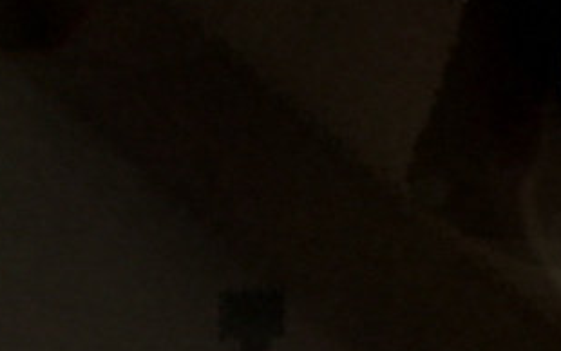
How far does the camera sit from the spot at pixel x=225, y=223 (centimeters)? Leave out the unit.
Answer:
25.4
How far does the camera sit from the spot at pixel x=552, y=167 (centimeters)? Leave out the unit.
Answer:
25.9
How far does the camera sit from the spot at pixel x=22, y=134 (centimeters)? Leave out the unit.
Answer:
25.7
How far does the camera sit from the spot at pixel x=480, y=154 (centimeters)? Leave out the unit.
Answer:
25.9
